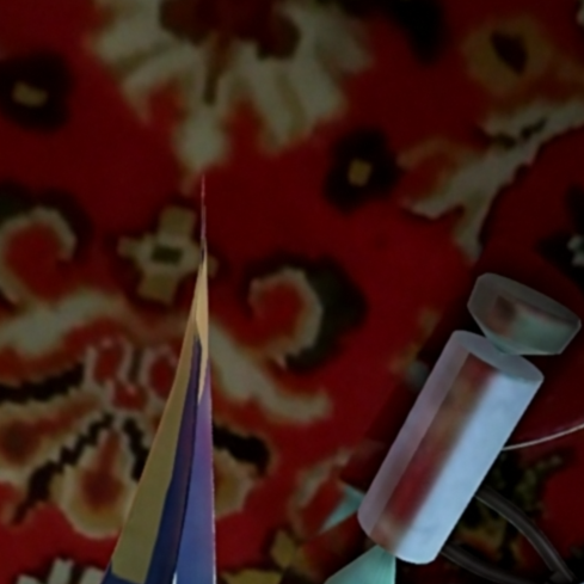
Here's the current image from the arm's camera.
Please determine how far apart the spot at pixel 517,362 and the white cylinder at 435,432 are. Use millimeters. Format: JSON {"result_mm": 37}
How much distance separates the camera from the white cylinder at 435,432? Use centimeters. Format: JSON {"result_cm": 24.3}
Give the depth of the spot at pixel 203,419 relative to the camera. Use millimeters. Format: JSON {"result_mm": 118}
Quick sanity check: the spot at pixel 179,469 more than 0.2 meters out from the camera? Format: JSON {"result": false}
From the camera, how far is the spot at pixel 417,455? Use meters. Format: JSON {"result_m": 0.246}
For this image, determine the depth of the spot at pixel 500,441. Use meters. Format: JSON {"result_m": 0.242}
